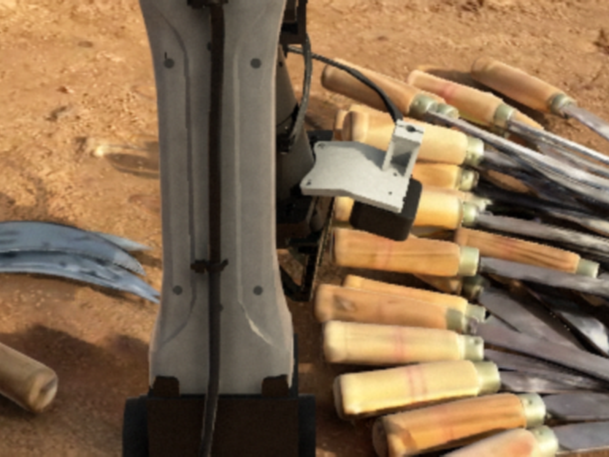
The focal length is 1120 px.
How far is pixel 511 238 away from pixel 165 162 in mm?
490

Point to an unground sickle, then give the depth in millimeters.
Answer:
(362, 305), 831 millimeters

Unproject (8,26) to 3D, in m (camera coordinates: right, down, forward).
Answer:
(-0.350, -0.239, 1.324)

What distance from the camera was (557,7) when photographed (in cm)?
145.5

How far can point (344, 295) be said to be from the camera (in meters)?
0.84

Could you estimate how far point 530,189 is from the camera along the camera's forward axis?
102.7 centimetres

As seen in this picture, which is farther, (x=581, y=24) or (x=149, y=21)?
(x=581, y=24)

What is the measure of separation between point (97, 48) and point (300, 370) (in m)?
0.60

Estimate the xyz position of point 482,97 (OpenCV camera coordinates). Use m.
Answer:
(0.170, -0.125, 1.076)

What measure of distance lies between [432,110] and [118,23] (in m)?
0.49

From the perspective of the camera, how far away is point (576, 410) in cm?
76.0

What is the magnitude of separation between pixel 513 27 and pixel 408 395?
2.450 feet

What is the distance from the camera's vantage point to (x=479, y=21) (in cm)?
140.5

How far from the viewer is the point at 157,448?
49.3 cm

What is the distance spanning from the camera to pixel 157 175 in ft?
3.45

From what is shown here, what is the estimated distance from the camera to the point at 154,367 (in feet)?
1.59

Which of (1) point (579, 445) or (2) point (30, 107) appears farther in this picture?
(2) point (30, 107)

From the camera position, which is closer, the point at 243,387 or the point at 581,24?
the point at 243,387
